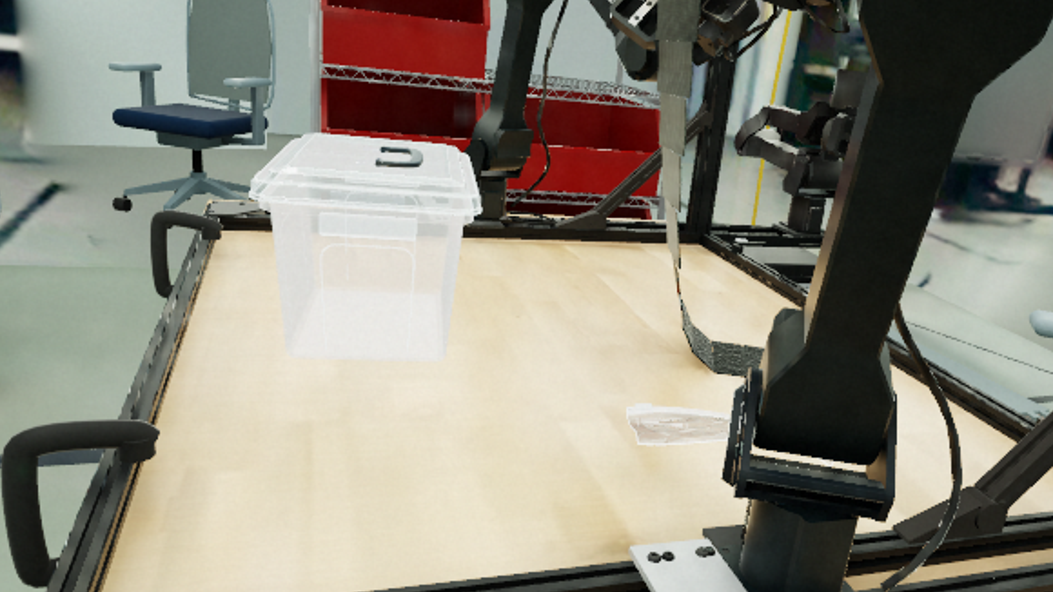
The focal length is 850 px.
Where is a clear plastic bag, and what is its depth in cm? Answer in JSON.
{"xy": [698, 427], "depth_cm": 63.7}
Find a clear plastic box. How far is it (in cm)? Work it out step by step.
Position in the image: (340, 287)
Edge pixels: (277, 280), (453, 292)
Span in pixels = √((453 − 277)² + (292 − 280)²) = 176 px
Real span ≈ 15.1 cm
Distance = focal length × real span ÷ span in pixels = 850 × 15.1 ÷ 176 = 72.9 cm
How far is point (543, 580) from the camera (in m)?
0.482
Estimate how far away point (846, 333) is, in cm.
42.6
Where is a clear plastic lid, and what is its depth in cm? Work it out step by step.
Position in the image: (364, 173)
Edge pixels: (265, 165), (475, 180)
Span in pixels = √((475 − 265)² + (180 − 165)²) = 211 px
Real span ≈ 18.5 cm
Distance = focal length × real span ÷ span in pixels = 850 × 18.5 ÷ 211 = 74.5 cm
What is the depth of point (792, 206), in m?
1.490
